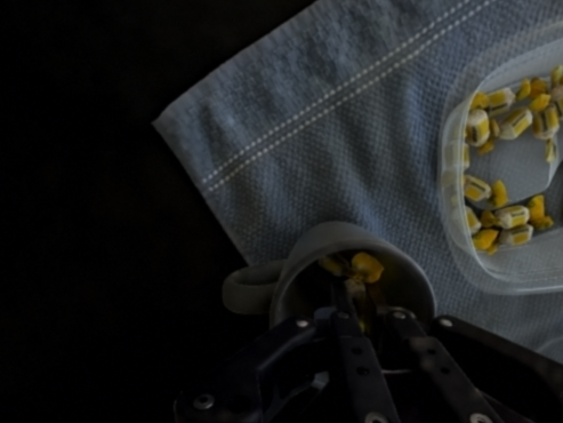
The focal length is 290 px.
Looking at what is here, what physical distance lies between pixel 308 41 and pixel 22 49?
0.20 meters

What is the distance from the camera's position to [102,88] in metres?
0.25

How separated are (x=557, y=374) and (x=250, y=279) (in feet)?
0.54

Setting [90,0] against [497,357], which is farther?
[90,0]

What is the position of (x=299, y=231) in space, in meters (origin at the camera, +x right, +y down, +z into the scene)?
(0.019, 0.020, 0.242)

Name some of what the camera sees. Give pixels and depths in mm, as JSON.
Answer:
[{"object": "sweet", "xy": [473, 185], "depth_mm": 214}]

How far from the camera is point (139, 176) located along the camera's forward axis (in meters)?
0.25

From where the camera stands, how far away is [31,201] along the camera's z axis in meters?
0.26

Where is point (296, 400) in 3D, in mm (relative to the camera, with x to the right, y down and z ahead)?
(18, 196, 273)

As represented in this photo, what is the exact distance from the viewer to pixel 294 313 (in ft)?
0.64

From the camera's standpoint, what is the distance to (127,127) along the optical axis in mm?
249

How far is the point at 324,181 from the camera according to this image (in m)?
0.23

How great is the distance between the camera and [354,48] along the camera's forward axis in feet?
0.72

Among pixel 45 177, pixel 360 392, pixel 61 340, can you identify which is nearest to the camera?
pixel 360 392

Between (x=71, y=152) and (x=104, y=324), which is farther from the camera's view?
(x=104, y=324)

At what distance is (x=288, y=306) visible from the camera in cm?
19.1

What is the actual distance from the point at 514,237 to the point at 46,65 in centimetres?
38.2

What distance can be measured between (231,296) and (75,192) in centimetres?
17.3
